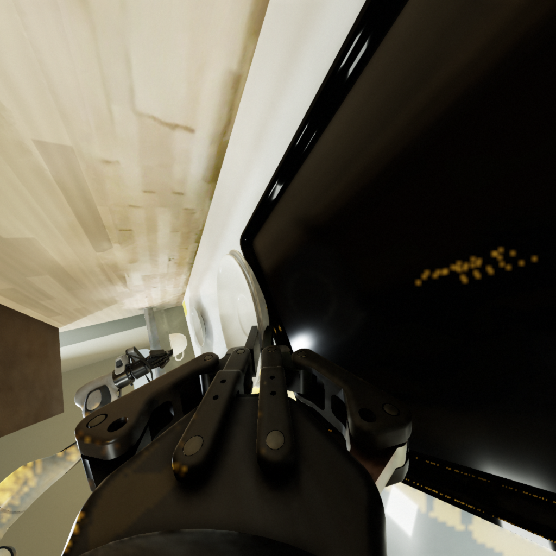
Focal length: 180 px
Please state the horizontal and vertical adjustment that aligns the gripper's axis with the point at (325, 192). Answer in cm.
5.7 cm to the right / 12.7 cm up
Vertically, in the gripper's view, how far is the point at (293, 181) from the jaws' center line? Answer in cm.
14.7 cm up
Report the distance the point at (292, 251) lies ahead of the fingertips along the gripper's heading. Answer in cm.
7.3 cm
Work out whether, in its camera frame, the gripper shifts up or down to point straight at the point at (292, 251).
Up
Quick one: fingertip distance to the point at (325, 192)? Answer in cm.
14.3 cm
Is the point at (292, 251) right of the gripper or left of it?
Right
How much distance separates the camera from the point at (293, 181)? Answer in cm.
20.0 cm
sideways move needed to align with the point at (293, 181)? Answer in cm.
3.0 cm to the right
